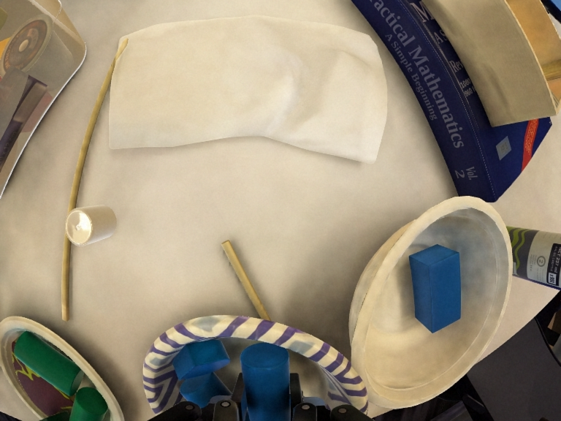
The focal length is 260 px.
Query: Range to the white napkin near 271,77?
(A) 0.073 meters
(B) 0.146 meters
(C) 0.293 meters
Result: B
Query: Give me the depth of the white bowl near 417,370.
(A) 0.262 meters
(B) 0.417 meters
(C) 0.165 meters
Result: C
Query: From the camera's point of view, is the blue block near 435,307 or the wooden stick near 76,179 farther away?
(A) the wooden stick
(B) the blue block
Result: B
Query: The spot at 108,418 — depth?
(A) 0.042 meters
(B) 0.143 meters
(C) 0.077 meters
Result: B
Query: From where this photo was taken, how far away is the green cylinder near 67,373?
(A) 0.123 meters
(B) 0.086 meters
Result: A
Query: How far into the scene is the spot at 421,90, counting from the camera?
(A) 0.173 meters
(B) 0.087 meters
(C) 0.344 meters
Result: A
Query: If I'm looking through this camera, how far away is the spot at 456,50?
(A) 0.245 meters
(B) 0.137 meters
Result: B
